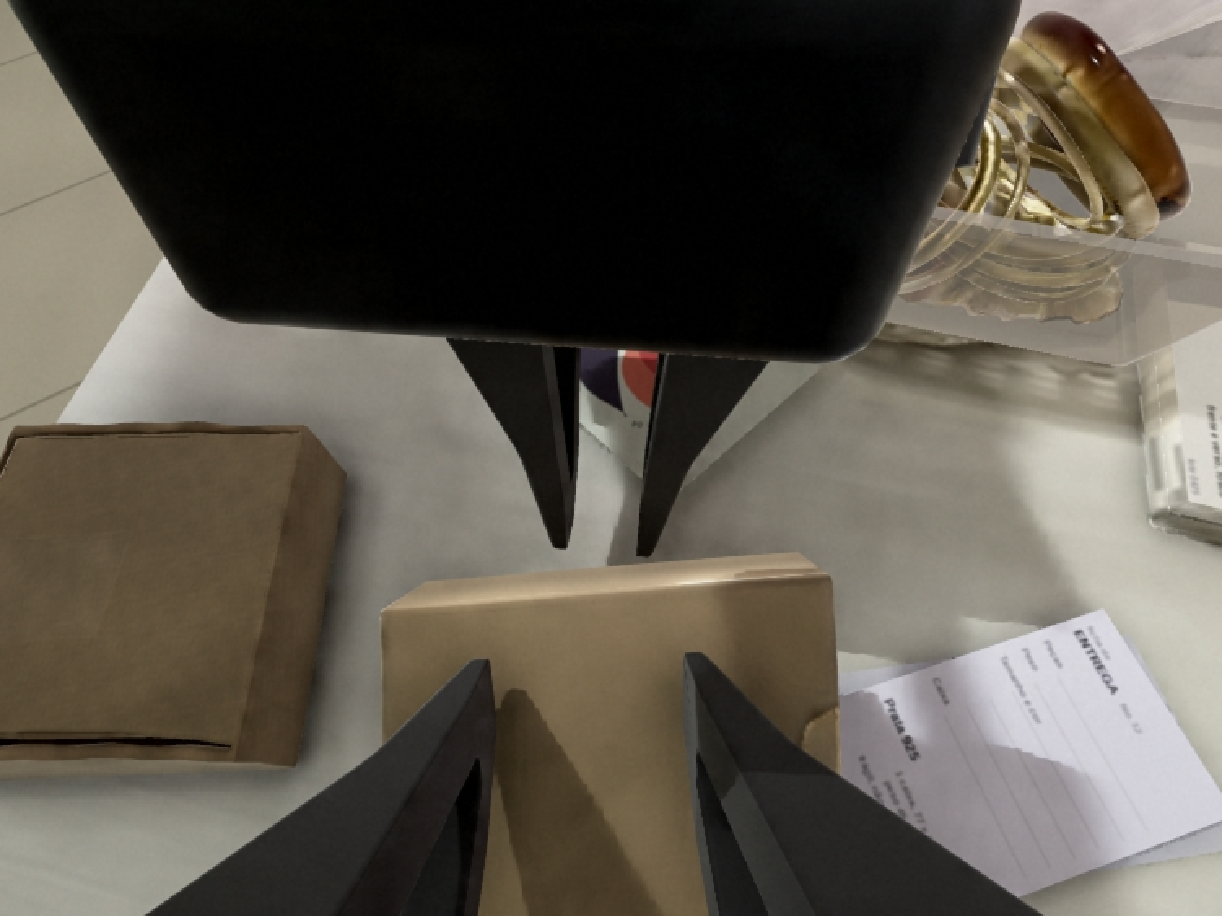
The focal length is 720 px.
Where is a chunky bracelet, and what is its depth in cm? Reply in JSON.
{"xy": [1051, 31], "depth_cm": 19.6}
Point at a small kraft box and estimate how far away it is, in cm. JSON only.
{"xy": [62, 669], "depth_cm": 15.0}
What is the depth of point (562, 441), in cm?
14.5
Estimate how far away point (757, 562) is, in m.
0.130
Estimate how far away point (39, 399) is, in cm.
111.3
